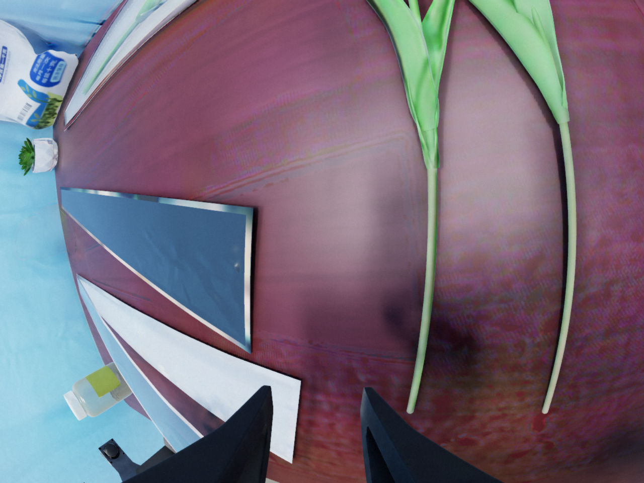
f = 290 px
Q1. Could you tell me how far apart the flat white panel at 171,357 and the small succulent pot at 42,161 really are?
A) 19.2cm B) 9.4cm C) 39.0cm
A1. C

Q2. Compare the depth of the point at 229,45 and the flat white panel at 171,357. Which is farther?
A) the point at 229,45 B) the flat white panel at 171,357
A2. B

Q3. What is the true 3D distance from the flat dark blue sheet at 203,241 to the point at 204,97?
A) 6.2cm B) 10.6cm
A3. B

